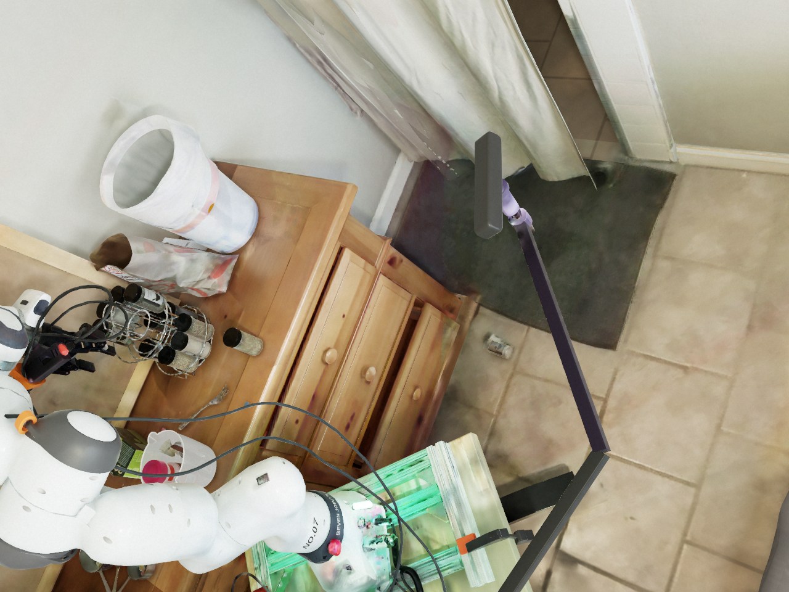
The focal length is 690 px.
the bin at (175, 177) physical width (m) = 0.21
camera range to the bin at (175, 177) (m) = 1.48
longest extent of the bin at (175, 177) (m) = 0.37
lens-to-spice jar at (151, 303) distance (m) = 1.57
